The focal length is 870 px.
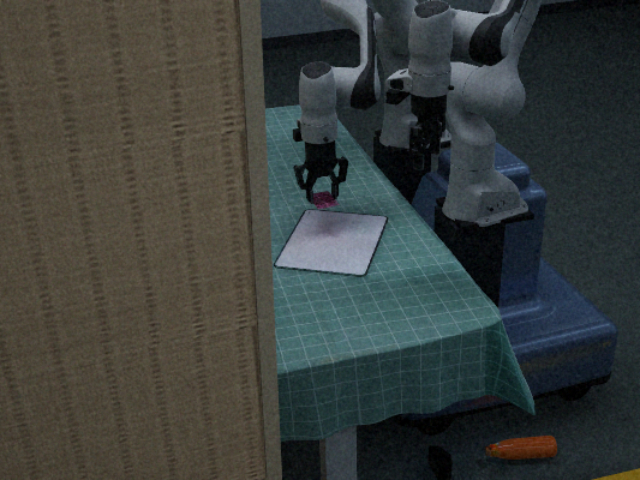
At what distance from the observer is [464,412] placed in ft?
8.354

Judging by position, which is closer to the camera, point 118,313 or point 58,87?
point 58,87

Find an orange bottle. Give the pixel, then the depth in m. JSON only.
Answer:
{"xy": [512, 448], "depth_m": 2.496}

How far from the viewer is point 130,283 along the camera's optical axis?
123.7 centimetres

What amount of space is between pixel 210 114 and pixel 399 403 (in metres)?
0.923

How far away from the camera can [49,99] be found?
42.42 inches

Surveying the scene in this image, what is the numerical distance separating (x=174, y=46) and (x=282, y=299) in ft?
3.092

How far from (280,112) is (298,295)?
1.139 meters

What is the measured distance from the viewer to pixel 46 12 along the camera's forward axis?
3.372 feet

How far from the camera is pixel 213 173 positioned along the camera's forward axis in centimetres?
119.5

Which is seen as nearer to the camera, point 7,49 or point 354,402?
point 7,49

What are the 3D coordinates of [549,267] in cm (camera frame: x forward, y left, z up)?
(286.2, -76.2, -9.0)

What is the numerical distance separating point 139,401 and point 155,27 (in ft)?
1.908

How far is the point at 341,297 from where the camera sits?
1.952 metres

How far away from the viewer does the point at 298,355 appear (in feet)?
5.806

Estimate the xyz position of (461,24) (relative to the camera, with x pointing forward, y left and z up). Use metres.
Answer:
(1.744, -0.286, 0.435)

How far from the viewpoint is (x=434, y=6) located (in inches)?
67.07

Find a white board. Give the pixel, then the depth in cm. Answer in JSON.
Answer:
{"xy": [328, 235], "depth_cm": 218.8}

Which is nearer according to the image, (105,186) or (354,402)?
(105,186)
